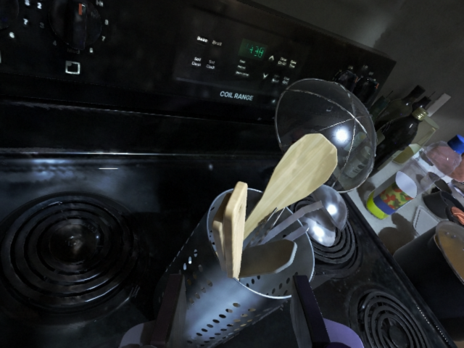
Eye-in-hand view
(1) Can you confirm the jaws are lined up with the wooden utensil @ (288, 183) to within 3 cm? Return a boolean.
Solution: false
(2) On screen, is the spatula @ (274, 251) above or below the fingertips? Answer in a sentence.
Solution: The spatula @ (274, 251) appears above the fingertips in the 2D image.
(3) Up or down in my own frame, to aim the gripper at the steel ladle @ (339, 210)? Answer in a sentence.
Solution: In the gripper frame, the vertical direction toward the steel ladle @ (339, 210) is down.
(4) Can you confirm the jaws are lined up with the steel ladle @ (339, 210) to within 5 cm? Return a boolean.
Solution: false
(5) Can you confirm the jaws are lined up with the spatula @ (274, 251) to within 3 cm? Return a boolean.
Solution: false
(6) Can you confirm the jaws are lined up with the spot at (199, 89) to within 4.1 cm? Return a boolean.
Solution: false
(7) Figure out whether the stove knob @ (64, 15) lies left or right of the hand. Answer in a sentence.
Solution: The stove knob @ (64, 15) lies to the gripper's left.
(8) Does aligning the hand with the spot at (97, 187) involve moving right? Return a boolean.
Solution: false
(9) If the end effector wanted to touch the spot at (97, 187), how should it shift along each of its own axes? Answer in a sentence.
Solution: The hand-frame displacement from the fingertips to the spot at (97, 187) is 21.1 cm to the left, 7.3 cm down and 30.0 cm forward.
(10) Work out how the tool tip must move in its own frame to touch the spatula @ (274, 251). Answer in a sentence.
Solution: The hand-frame displacement from the fingertips to the spatula @ (274, 251) is 3.4 cm to the right, 5.4 cm down and 10.5 cm forward.
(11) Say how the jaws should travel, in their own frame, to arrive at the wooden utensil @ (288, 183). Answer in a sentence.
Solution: Measured from the fingertips in the end effector's frame, the wooden utensil @ (288, 183) lies 5.9 cm to the right, 2.0 cm down and 18.2 cm forward.
